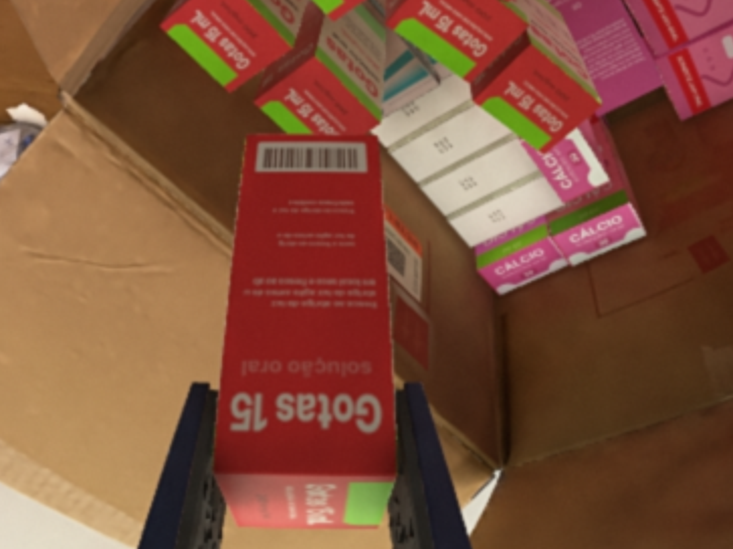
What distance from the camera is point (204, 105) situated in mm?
267

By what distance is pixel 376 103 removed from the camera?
26.1 centimetres

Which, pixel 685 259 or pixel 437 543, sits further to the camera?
pixel 685 259

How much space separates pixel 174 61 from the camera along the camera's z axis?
0.263 m

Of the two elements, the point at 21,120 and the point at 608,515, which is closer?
the point at 608,515

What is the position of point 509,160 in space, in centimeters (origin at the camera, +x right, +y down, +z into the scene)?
(9.0, -7.2, 40.3)

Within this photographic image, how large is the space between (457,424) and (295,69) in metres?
0.204

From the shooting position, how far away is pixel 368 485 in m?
0.115

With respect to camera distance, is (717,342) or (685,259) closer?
(717,342)

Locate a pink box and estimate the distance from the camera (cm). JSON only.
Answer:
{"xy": [521, 259], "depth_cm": 43.7}

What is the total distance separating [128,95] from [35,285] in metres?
0.079

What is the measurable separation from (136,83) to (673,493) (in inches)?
11.24

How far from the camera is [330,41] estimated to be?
252 millimetres

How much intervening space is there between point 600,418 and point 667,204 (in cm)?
16.0

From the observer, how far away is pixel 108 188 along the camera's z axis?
0.220 m

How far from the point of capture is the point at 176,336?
25.1 cm

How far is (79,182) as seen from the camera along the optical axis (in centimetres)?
21.5

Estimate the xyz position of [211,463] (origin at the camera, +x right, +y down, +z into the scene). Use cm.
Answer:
(-2.7, 3.3, 11.0)
